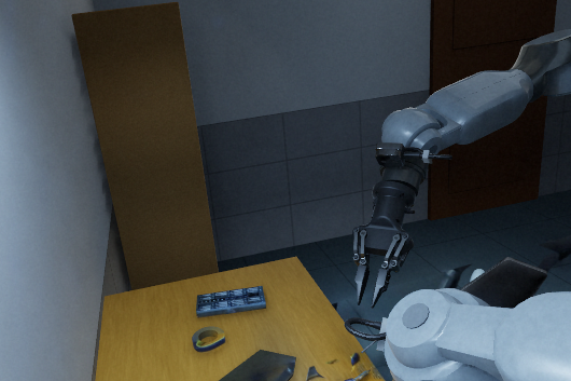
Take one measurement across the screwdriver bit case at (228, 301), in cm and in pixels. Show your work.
True size ~ 15.0 cm
Edge pixels: (196, 306), (264, 297)
Size in pixels = sqrt((264 - 196)**2 + (306 - 297)**2) = 69 px
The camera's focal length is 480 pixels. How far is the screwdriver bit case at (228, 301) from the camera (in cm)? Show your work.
Depth = focal length * true size / size in pixels = 480 * 15.0 / 69 = 104.3 cm
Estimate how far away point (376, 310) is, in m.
2.44
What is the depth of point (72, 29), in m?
1.48
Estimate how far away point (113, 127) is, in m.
1.45
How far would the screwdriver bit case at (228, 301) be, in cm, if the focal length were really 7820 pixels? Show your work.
Depth = focal length * true size / size in pixels = 7820 * 15.0 / 69 = 1700.0 cm
